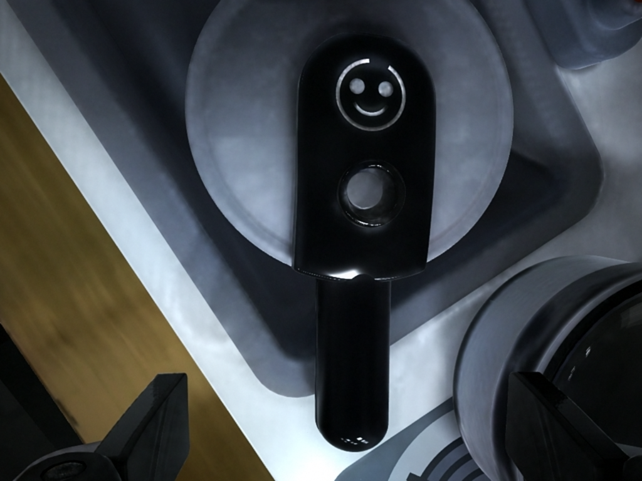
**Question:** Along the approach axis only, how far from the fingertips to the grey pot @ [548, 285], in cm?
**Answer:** Approx. 7.0 cm.

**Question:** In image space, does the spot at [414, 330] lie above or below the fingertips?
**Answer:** In the photo, the spot at [414, 330] is above the fingertips.

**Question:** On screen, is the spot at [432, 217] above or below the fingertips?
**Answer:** In the image, the spot at [432, 217] is above the fingertips.

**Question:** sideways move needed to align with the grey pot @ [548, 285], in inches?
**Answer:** Around 3.3 in right.

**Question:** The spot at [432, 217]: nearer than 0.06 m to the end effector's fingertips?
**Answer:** no

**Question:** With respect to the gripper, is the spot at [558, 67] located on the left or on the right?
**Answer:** I'd say right.

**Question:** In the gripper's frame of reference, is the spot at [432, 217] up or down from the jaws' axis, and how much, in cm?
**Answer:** Shift 3.9 cm up.

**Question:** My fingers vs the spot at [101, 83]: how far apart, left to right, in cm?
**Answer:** Something like 9.2 cm left.

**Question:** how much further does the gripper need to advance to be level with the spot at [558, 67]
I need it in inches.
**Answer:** Approximately 4.2 in.

